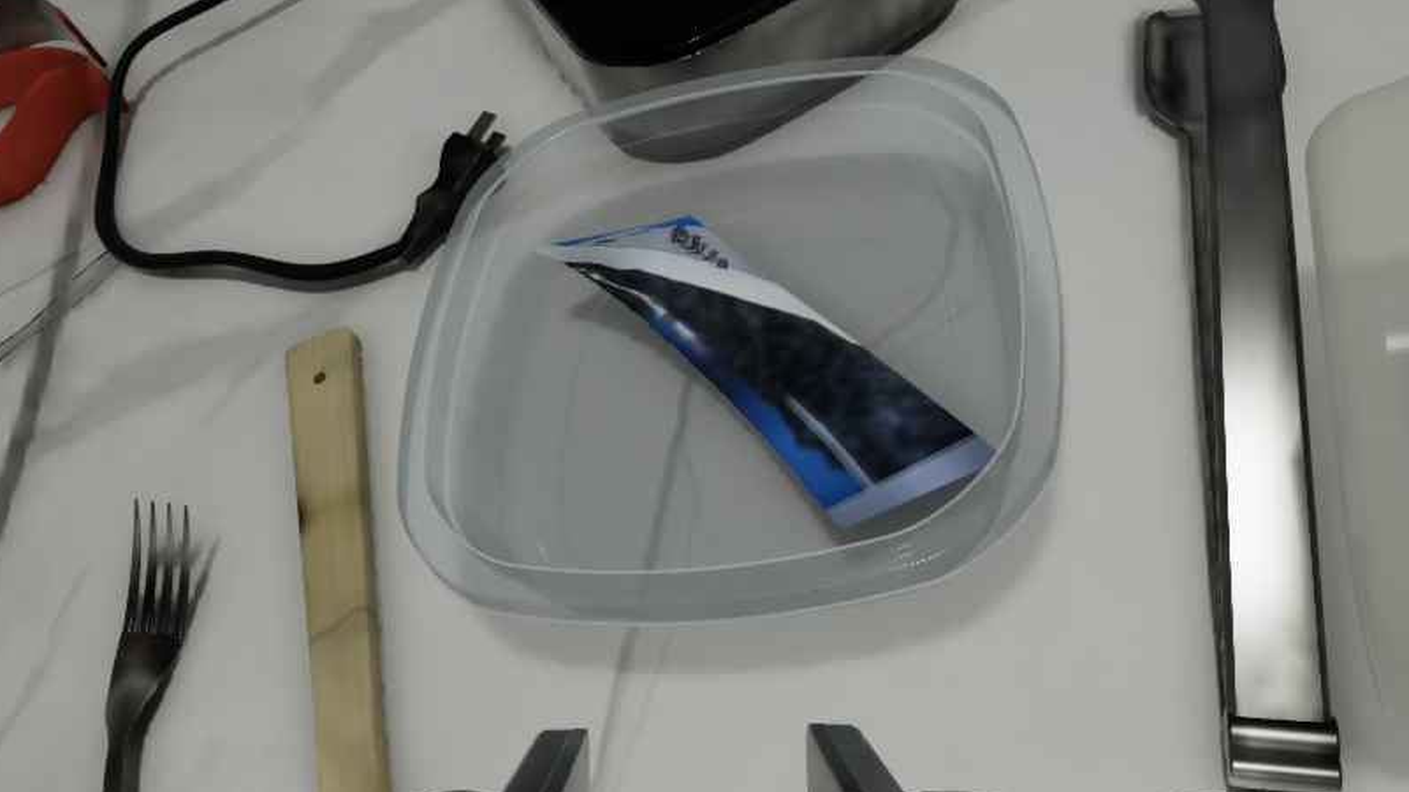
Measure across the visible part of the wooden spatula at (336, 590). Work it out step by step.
True span ≈ 2.0 cm
Opposite edges: (304, 593), (376, 588)
Span in the image = √((376 − 304)² + (593 − 588)²) = 72 px
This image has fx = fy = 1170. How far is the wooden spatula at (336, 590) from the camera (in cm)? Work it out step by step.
Distance = focal length × true span / span in the image = 1170 × 2.0 / 72 = 32.5 cm
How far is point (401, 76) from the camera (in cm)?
47.8
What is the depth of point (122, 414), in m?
0.413
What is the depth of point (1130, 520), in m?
0.287
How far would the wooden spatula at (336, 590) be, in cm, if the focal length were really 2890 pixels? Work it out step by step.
Distance = focal length × true span / span in the image = 2890 × 2.0 / 72 = 80.3 cm
